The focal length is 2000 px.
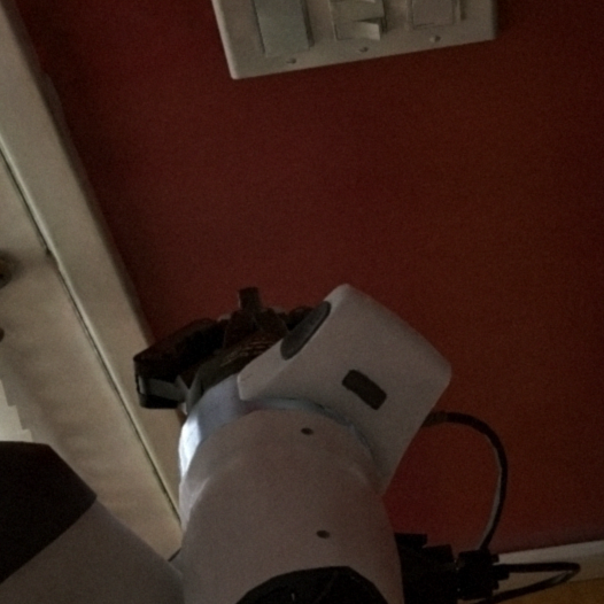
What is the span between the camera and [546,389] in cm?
178.9

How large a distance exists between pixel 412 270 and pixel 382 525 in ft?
2.52

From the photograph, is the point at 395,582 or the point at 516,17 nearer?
the point at 395,582

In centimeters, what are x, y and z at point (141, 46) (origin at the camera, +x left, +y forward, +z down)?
(9.9, 123.4, -15.8)

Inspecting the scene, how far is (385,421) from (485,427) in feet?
0.30

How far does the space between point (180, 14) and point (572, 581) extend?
120.2 cm

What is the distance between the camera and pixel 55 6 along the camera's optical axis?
1186mm

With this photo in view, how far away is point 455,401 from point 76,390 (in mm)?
345

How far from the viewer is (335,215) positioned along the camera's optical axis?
145.6 centimetres

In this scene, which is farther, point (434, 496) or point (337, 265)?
point (434, 496)

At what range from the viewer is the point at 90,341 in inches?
63.10

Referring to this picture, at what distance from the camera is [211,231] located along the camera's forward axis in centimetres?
145.7

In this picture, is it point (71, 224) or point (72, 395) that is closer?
point (71, 224)

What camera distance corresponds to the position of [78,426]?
1748 mm

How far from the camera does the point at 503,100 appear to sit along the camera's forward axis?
1338mm

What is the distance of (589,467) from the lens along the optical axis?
1.98 meters

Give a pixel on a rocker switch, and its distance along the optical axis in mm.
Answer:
[284,38], 1221 mm

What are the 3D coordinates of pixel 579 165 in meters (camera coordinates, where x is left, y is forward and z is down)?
(-0.198, 1.429, -0.097)
